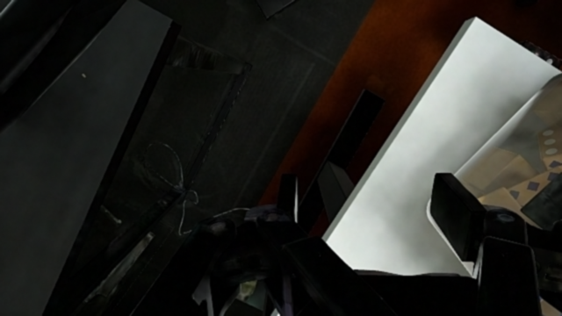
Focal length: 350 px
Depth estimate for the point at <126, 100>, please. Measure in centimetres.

37.4 cm

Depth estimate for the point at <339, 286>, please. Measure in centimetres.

8.2 cm

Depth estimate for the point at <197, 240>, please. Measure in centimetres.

11.0 cm

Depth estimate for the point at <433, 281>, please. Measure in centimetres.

9.3 cm

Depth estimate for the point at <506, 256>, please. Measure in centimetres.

9.3 cm

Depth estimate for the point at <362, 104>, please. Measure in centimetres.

105.7 cm

